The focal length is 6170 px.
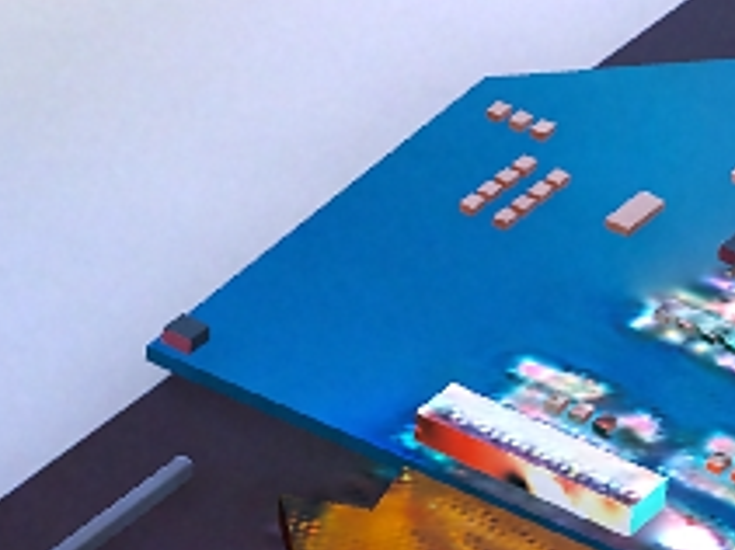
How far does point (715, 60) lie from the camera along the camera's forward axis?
451 millimetres

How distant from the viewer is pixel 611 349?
0.42 m

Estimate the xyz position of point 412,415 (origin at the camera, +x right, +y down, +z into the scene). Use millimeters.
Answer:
(3, 9, 410)

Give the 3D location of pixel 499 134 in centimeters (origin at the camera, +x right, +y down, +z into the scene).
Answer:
(0.9, -1.0, 44.0)

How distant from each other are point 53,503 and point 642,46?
0.242ft

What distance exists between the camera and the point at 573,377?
0.41 meters

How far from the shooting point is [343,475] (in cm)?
40.6

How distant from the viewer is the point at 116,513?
0.40 m

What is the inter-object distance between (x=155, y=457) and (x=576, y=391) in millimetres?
29

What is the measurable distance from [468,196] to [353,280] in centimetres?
1.3

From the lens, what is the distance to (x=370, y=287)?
16.64 inches

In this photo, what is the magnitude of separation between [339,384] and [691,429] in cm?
2.4

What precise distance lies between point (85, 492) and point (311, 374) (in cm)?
2.0

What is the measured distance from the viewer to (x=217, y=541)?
399mm

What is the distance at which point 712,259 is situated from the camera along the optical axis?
428 millimetres

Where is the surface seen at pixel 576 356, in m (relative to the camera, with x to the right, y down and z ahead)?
(0.014, 0.006, 0.417)

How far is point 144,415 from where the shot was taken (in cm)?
41.0

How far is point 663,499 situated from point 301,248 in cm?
3.7
